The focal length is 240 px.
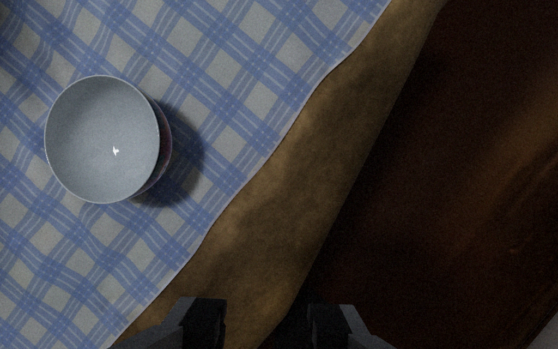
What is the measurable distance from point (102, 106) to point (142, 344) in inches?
10.49

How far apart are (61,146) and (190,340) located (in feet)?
0.868

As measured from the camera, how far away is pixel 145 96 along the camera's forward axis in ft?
0.699

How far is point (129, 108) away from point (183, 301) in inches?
9.52

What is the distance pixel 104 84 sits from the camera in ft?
0.749

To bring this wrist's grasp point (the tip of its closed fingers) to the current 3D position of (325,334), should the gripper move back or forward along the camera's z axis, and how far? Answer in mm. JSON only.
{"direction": "back", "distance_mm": 19}

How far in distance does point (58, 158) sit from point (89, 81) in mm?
80

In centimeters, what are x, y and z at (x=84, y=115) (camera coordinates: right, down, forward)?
(-19.6, -5.9, 24.5)

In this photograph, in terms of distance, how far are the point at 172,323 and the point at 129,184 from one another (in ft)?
0.742

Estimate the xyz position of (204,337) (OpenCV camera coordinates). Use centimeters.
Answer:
(-2.0, 4.3, 6.4)

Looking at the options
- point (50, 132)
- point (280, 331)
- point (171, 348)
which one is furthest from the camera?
point (280, 331)

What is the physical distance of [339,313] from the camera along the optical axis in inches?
2.90

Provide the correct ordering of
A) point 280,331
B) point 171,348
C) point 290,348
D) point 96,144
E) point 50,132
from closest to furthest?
point 171,348 < point 50,132 < point 96,144 < point 290,348 < point 280,331

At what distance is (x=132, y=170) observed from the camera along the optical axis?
260 mm

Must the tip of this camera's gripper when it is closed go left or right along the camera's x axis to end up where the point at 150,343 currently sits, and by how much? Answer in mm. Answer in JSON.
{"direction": "left", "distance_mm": 26}

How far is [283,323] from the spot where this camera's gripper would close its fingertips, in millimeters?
715

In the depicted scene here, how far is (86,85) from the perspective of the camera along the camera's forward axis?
225 millimetres

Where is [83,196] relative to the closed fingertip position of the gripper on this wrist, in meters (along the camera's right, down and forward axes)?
(-0.177, -0.030, 0.142)

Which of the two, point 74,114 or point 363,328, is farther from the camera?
point 74,114

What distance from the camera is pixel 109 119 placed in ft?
0.842

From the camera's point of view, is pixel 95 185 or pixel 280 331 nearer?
pixel 95 185

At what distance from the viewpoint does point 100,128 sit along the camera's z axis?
0.843 feet

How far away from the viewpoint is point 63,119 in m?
0.234

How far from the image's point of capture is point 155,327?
6.2 cm

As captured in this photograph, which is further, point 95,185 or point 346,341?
point 95,185

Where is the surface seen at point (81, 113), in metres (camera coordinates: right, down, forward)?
(-0.197, -0.061, 0.243)

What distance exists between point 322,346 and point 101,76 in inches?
10.27
